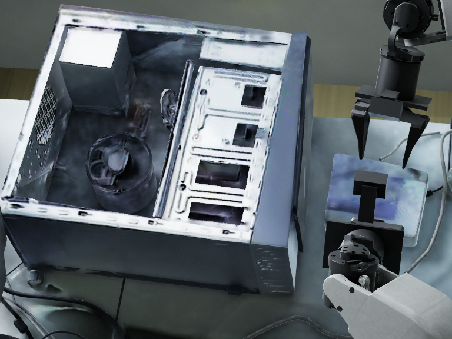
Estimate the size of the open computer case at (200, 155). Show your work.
Actual span ≈ 41.3 cm
Opposite edges: (18, 136), (310, 167)
Span in pixels = √((310 - 18)² + (167 - 136)²) = 294 px
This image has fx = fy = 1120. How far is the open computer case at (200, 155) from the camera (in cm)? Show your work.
Distance = focal length · actual span / span in pixels = 1120 · 41.3 / 294 = 157.3 cm
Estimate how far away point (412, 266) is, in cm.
159.1
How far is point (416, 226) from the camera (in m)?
1.611
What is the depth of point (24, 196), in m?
1.599
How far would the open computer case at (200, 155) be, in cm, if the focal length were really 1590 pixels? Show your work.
Distance = focal length · actual span / span in pixels = 1590 · 41.3 / 294 = 223.4 cm
